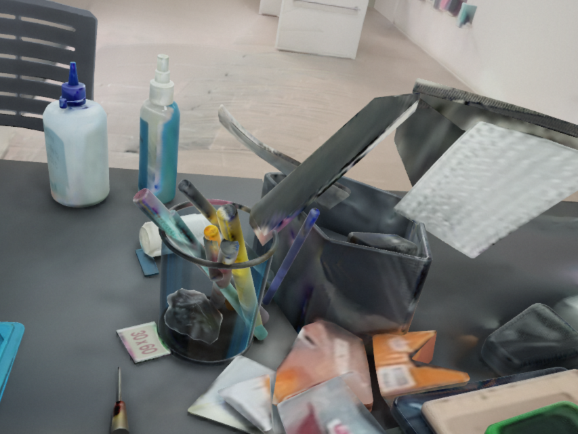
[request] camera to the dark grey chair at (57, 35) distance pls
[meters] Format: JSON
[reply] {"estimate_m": 1.133}
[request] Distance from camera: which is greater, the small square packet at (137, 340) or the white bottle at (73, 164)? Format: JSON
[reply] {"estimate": "white bottle"}
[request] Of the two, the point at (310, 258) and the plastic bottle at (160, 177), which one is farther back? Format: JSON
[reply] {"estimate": "plastic bottle at (160, 177)"}
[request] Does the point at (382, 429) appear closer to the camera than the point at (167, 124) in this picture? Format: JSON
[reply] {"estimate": true}
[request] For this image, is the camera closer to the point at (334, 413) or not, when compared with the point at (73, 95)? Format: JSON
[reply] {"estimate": true}
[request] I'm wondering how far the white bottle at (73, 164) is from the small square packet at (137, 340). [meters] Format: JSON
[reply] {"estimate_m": 0.208}
